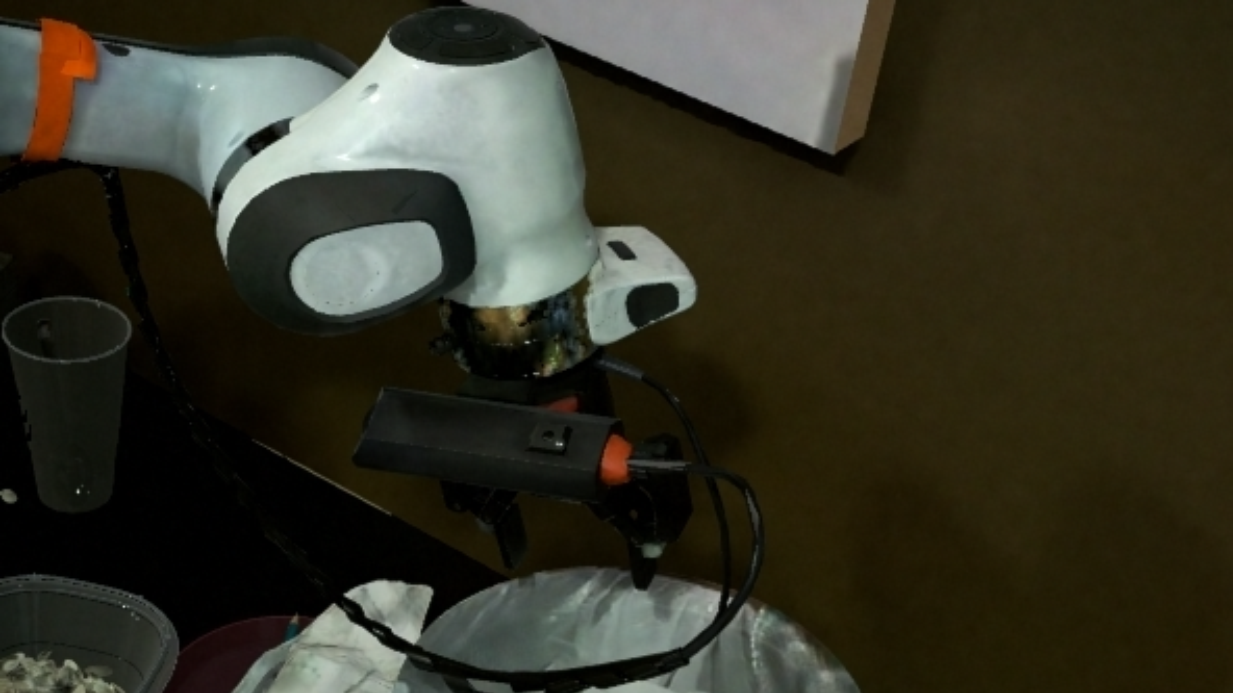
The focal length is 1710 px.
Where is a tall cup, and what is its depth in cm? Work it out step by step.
Pixel: (84, 388)
Edge pixels: (66, 298), (66, 511)
Apparent size = 511 - 298 = 213 px
Actual size ≈ 18.1 cm
Distance = focal length * actual size / apparent size = 1710 * 18.1 / 213 = 145.3 cm
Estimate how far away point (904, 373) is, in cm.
120.9
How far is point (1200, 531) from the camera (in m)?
1.147
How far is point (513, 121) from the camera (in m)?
0.790
